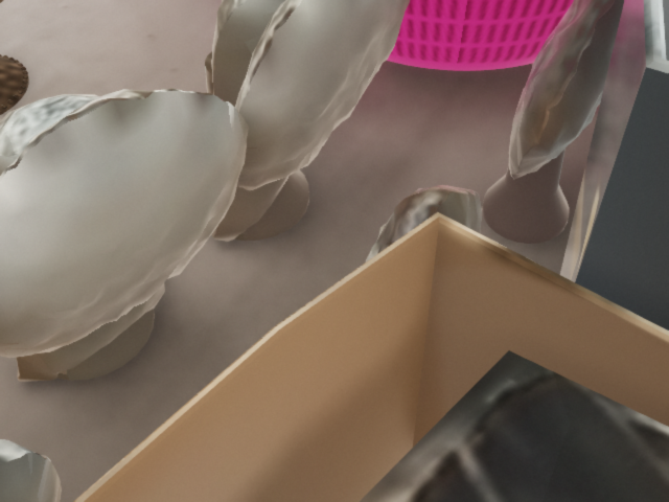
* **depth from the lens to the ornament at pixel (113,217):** 24.2 centimetres
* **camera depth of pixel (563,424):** 19.1 centimetres
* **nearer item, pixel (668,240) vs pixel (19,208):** pixel (668,240)
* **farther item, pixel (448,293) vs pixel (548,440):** pixel (448,293)
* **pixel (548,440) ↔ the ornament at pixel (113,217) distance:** 14.0 centimetres
